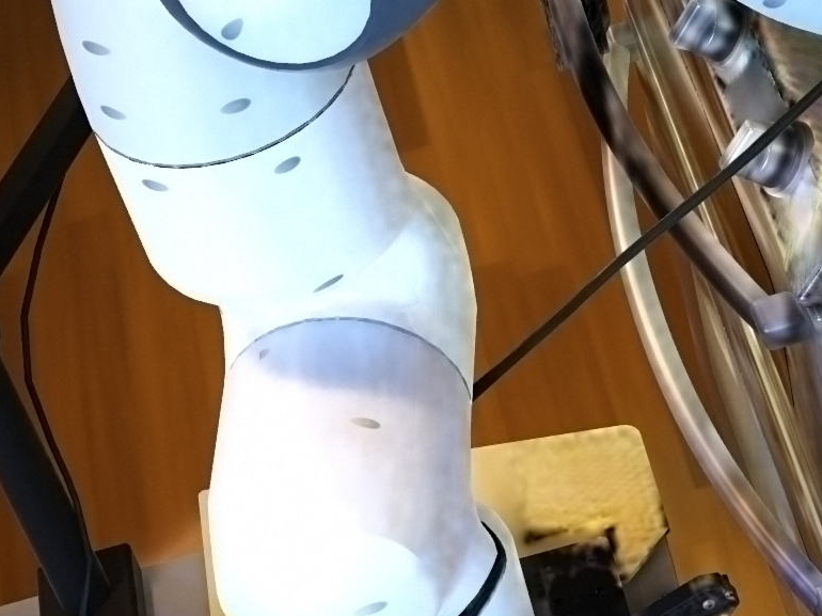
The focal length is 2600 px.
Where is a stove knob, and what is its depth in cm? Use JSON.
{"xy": [710, 22], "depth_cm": 172.3}
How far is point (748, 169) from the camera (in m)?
1.635
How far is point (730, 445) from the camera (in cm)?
257.0
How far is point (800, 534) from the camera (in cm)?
208.2
